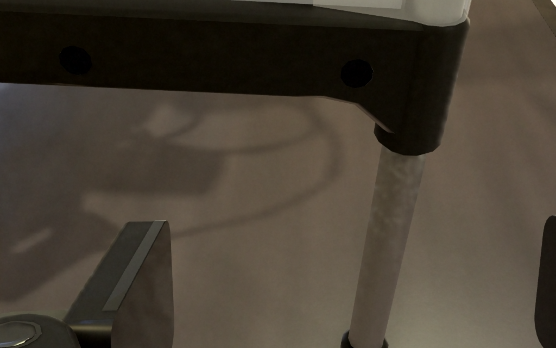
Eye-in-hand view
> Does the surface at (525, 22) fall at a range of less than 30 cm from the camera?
no
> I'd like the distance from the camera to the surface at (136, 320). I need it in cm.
7.9
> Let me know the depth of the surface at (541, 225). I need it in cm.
33.6
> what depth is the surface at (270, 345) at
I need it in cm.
27.4
